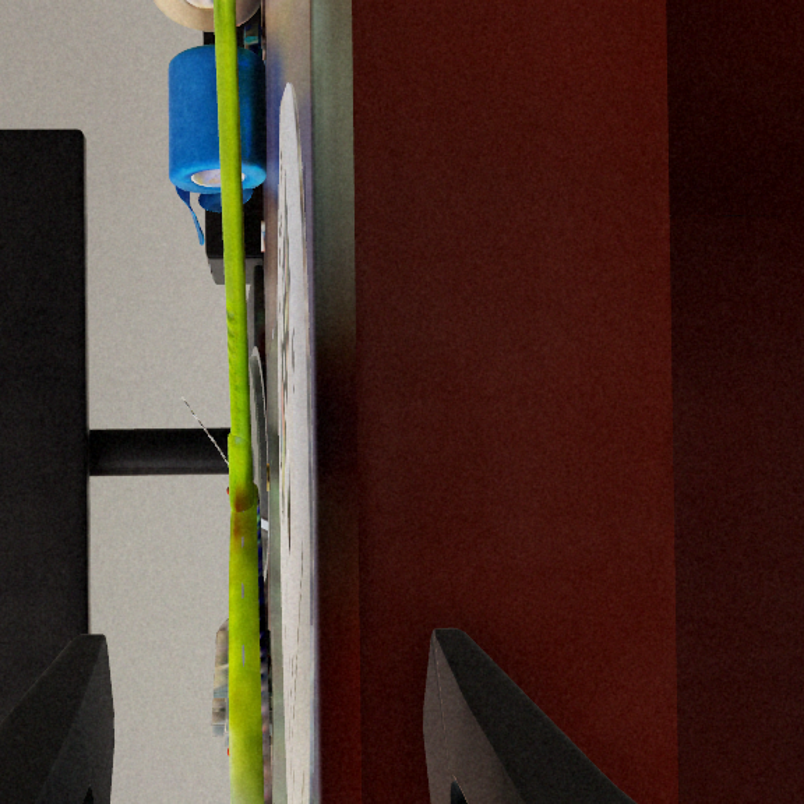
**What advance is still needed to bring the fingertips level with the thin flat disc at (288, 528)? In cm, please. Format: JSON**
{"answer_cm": 5}

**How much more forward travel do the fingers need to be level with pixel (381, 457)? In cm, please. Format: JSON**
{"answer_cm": 3}

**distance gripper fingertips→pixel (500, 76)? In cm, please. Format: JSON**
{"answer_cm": 8}

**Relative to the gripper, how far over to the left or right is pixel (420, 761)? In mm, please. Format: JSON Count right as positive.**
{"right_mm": 19}

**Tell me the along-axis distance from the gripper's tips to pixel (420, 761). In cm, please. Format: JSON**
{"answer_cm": 1}

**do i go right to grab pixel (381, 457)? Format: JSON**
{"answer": true}

